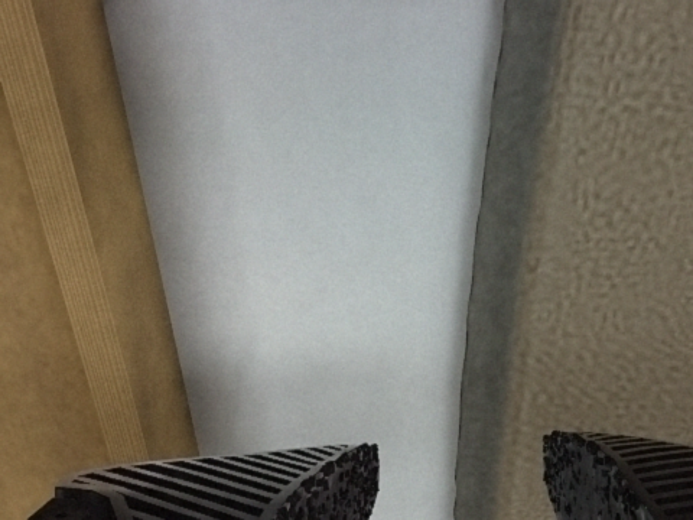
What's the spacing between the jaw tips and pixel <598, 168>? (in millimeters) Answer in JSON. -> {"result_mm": 61}
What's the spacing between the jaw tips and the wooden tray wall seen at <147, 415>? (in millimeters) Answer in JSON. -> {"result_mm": 71}
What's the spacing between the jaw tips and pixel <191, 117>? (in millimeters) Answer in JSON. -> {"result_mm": 83}
